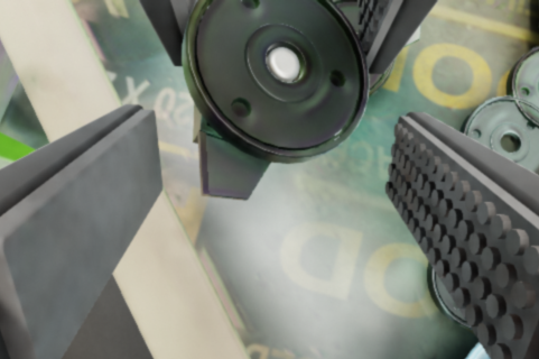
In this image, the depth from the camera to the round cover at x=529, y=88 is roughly 0.192 meters.
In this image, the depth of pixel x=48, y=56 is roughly 0.185 meters.
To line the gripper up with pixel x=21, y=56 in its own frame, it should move 0.111 meters left and 0.013 meters up.
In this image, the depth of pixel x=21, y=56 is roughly 0.184 meters.
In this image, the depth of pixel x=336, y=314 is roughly 0.179 meters.
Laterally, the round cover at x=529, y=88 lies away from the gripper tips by 0.118 meters right.
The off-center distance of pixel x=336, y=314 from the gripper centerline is 0.026 meters right.
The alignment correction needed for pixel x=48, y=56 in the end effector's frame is 0.099 meters left and 0.013 meters up.
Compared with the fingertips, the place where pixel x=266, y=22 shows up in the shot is higher.
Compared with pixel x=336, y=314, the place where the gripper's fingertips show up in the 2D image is higher.
